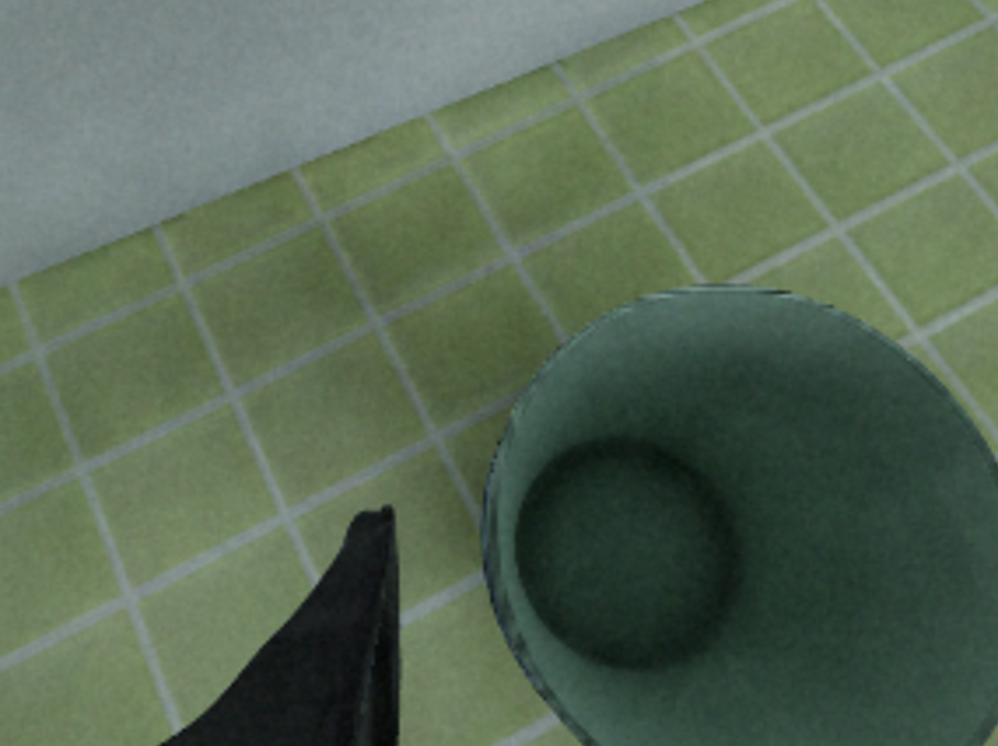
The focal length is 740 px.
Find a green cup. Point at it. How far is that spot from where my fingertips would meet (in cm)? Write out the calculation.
Where the fingertips would meet: pixel (720, 541), depth: about 11.8 cm
Green cup: pixel (705, 590), depth: about 17.7 cm
Forward = object depth - fingertip depth = 17.7 - 11.8 = 5.9 cm
Right of the fingertips: about 2.0 cm
Down from the fingertips: about 2.8 cm
Total distance = sqrt(forward^2 + right^2 + down^2) = sqrt(5.9^2 + 2.0^2 + 2.8^2) = 6.8 cm
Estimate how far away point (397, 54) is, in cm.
21.2
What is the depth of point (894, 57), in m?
0.25
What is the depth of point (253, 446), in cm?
21.4
